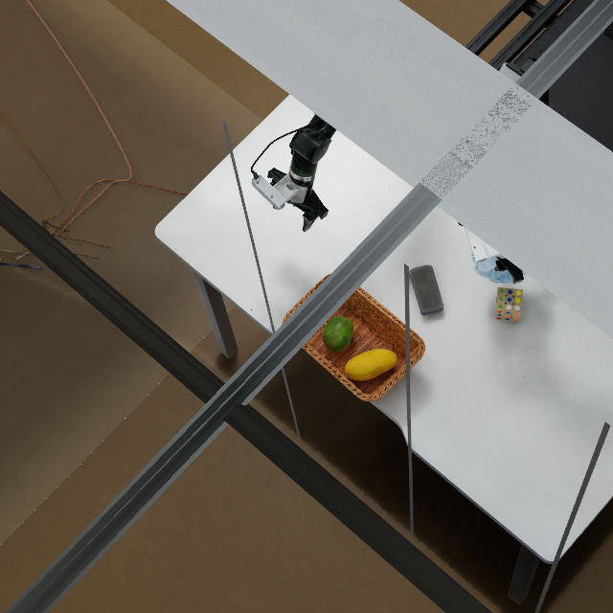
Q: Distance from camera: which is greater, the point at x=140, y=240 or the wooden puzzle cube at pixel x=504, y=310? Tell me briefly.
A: The point at x=140, y=240, by depth.
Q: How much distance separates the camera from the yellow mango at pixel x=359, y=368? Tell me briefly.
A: Roughly 3.21 m from the viewpoint.
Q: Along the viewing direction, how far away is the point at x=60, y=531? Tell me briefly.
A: The depth is 3.97 m.
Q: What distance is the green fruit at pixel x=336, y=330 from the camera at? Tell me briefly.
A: That's 3.24 m.
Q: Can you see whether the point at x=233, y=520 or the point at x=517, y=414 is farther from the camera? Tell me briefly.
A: The farther one is the point at x=233, y=520.
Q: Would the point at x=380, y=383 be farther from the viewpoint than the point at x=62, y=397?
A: No.
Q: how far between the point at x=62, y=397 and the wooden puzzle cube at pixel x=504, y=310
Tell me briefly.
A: That's roughly 1.43 m.
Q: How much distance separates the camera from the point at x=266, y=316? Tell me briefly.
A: It's 3.35 m away.
